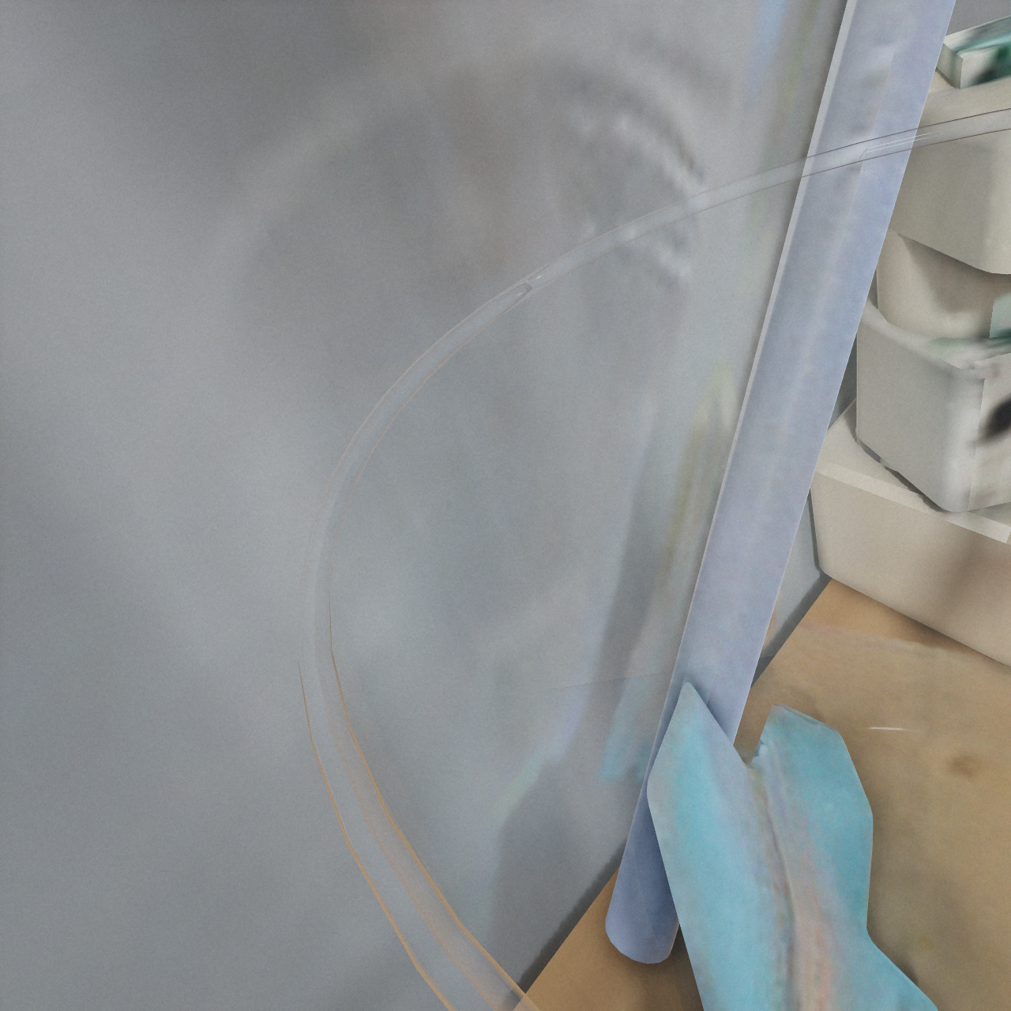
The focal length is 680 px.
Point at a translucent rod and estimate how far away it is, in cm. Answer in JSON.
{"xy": [856, 203], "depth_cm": 8.3}
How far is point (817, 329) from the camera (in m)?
0.086
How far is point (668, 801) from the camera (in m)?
0.079
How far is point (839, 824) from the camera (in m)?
0.103
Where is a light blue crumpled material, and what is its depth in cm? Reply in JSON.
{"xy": [727, 862], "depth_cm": 8.3}
